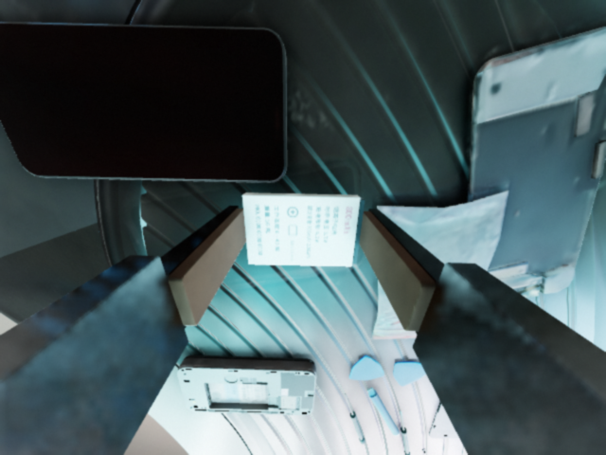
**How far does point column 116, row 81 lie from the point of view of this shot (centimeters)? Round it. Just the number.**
9

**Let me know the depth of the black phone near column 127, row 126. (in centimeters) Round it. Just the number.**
9

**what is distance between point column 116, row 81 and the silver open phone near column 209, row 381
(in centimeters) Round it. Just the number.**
20

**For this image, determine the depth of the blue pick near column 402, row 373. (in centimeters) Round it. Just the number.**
16

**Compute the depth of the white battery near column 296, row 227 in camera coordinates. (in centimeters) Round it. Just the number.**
8

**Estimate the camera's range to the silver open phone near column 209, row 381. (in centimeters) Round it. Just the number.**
16

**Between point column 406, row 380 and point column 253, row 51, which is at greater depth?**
point column 406, row 380

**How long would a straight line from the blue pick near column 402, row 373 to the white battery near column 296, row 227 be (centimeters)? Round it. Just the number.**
17

